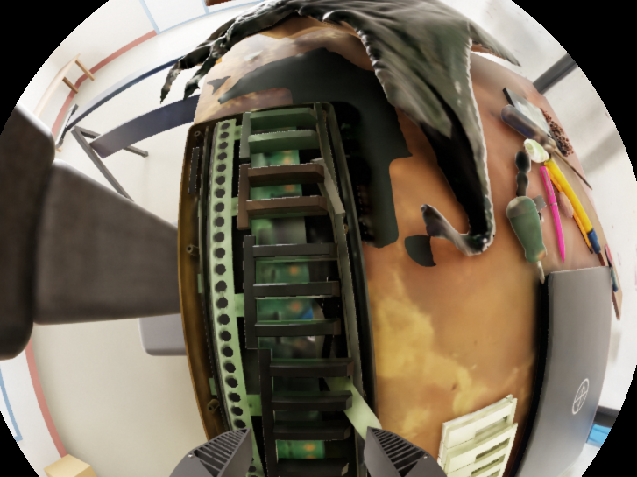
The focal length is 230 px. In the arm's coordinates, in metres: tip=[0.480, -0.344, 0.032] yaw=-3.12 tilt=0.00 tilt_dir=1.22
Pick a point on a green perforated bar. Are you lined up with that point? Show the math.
Green perforated bar: at (234, 396)
Going straight down, the gripper lands at: (308, 433)
Error right in the picture ≈ -0.052 m
Error up in the picture ≈ 0.024 m
Picture right, in the arm's axes = (cos(yaw), sin(yaw)) = (cos(-3.12), sin(-3.12)) = (-1.000, -0.022)
Picture up, in the arm's axes = (-sin(yaw), cos(yaw)) = (0.022, -1.000)
Move = error right × picture right + error up × picture up = -0.052 × (-1.000, -0.022) + 0.024 × (0.022, -1.000) = (0.053, -0.023) m
Target = tip + move = (0.480, -0.344) + (0.053, -0.023) = (0.533, -0.367) m
Length of the move = √(0.053² + (-0.023)²) = 0.058 m
Lined up (within 0.02 m)? 0.058 ≥ 0.02, so no
